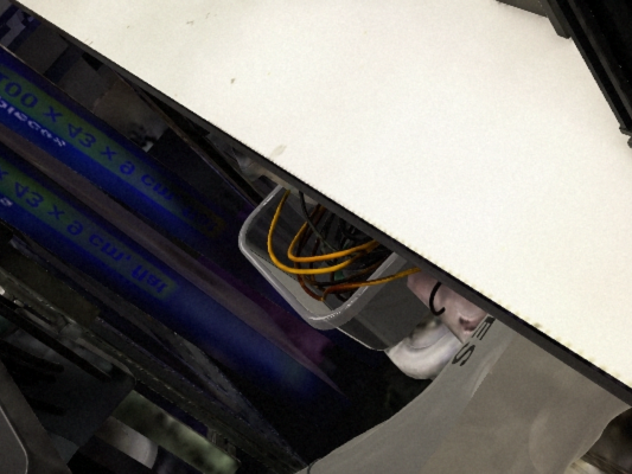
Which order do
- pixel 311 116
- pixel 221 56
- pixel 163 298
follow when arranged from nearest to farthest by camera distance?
pixel 311 116 → pixel 221 56 → pixel 163 298

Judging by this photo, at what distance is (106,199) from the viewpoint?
1.758 meters

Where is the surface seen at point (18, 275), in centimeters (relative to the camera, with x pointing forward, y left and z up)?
(76.7, 24.7, -3.2)

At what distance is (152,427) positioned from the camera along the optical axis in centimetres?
56.1

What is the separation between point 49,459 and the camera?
14.39 inches

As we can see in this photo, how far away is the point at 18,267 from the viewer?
0.766 metres

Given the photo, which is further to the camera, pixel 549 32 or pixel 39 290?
pixel 39 290

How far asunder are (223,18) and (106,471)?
54.0 centimetres

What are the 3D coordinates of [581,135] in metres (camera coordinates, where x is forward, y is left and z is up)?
(0.596, -0.174, 0.066)

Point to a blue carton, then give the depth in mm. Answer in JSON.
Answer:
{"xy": [132, 262], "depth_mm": 1452}

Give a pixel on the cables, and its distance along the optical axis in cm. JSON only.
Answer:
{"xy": [361, 254], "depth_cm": 97.1}

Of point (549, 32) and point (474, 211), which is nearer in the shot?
point (474, 211)

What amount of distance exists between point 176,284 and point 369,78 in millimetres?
803

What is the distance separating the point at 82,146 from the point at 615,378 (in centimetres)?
103.9

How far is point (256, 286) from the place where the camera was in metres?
1.590

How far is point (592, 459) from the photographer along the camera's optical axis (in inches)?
31.84

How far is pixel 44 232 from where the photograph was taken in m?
1.367

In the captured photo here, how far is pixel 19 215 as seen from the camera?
134.0 centimetres

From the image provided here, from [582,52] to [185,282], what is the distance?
42.91 inches
